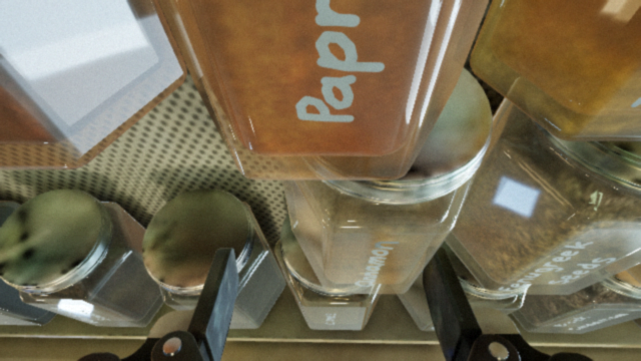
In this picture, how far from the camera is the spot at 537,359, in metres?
About 0.095 m.
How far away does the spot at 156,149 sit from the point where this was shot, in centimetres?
The depth is 18.3 cm.
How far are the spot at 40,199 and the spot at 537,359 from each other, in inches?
About 10.4 in, straight-line.
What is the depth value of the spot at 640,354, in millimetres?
About 249 mm from the camera.
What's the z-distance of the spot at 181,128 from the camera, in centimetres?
Somewhere near 16.9 cm.
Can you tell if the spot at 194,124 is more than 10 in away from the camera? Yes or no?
No.
